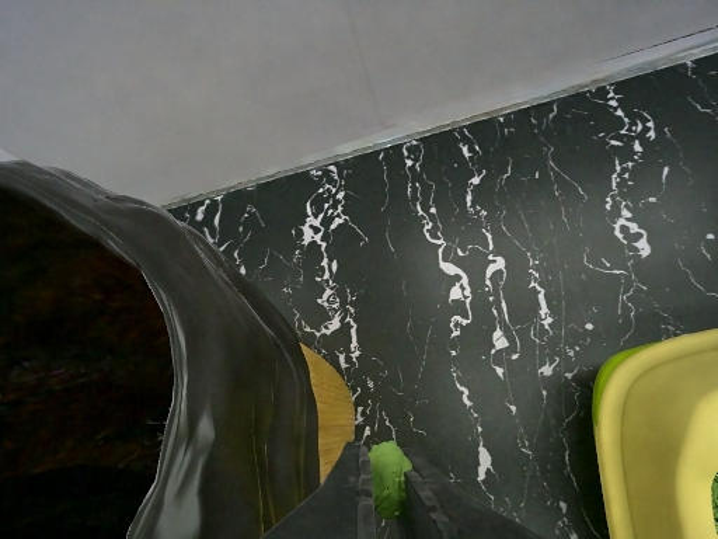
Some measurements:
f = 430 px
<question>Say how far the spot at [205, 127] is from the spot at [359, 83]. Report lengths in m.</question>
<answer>0.176 m</answer>
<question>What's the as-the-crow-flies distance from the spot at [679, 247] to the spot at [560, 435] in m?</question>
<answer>0.205 m</answer>
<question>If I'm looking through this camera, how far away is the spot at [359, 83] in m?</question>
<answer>0.453 m</answer>
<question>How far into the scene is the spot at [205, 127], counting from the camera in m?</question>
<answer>0.476 m</answer>
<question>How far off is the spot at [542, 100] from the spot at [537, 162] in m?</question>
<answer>0.093 m</answer>
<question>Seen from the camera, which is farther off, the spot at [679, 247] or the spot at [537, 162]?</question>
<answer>The spot at [537, 162]</answer>
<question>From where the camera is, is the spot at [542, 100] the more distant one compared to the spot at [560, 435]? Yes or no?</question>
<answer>Yes</answer>
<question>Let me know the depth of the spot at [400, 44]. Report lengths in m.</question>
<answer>0.415 m</answer>
